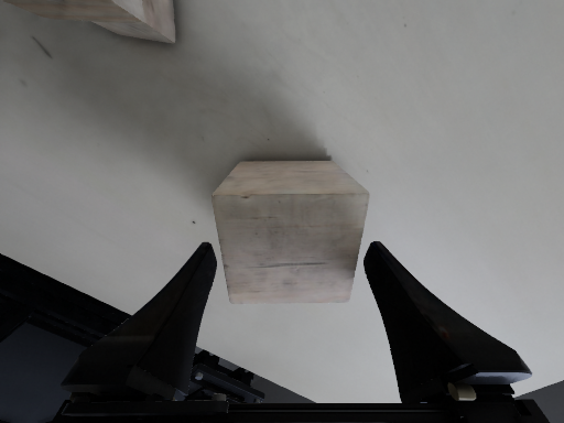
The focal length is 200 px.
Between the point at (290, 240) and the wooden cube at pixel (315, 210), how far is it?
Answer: 2.2 cm
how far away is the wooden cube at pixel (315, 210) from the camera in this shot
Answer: 10.2 cm
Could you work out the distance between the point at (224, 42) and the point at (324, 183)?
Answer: 12.0 cm
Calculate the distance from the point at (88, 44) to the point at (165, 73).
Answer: 5.1 cm
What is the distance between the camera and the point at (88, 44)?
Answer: 13.5 cm
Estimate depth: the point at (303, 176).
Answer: 12.5 cm
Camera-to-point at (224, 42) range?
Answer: 13.5 cm
